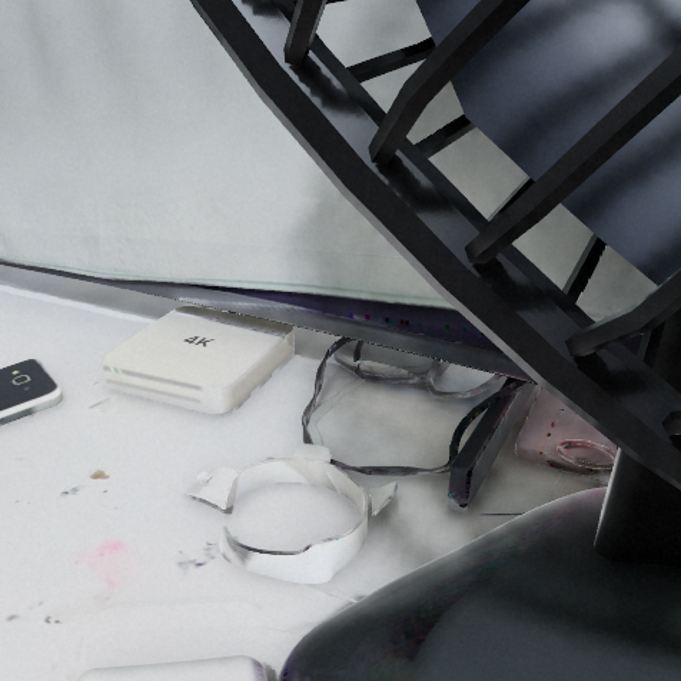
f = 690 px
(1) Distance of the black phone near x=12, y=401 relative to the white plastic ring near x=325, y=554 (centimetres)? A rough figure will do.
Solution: Approximately 26 cm
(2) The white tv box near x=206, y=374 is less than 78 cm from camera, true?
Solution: Yes
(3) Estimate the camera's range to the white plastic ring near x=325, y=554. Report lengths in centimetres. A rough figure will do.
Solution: Approximately 30 cm
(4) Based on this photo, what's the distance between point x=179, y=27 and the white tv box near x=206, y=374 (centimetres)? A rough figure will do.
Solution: Approximately 22 cm
